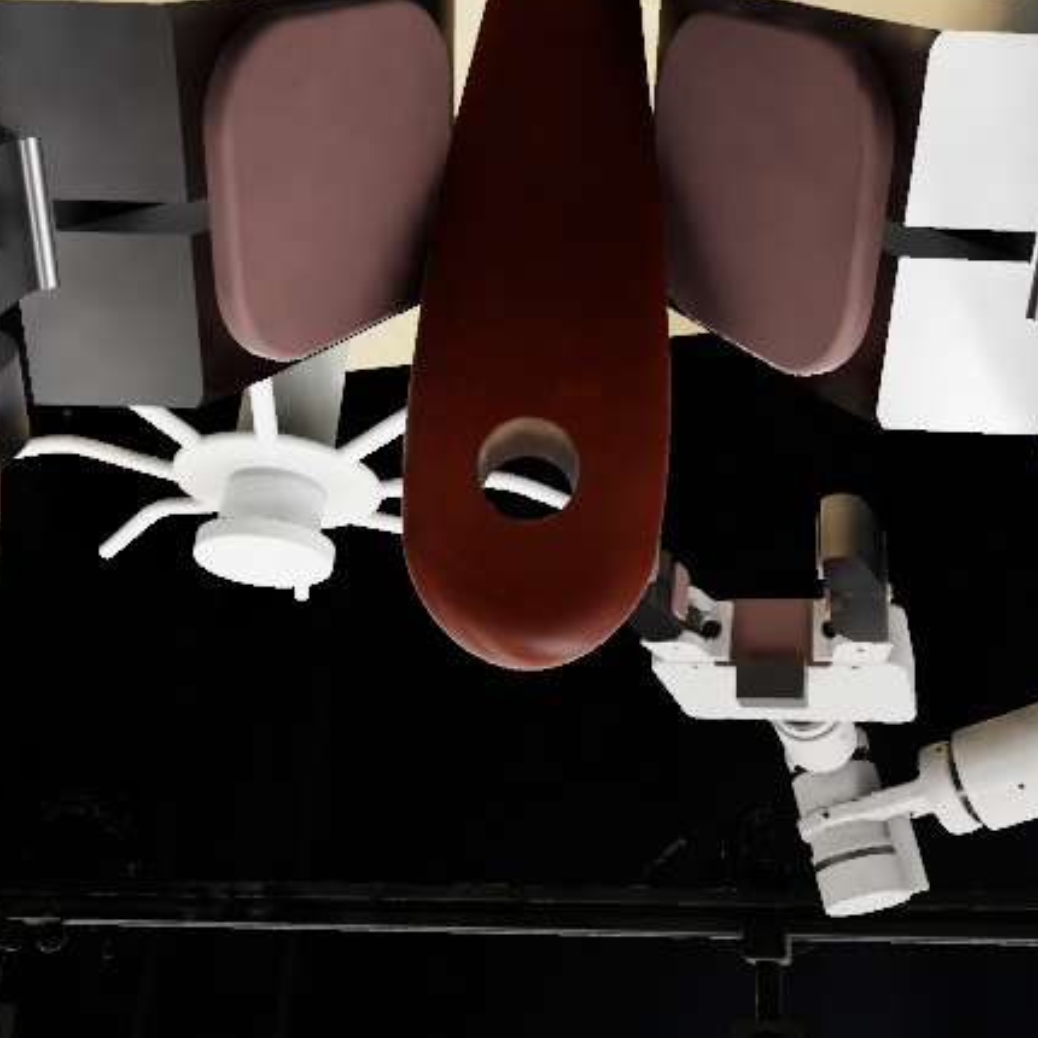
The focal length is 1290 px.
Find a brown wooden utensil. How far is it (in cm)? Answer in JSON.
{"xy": [590, 377], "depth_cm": 11.6}
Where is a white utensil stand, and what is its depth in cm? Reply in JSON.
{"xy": [286, 447], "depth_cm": 23.0}
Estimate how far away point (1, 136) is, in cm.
9.9
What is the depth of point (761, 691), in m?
0.759
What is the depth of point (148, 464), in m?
0.244
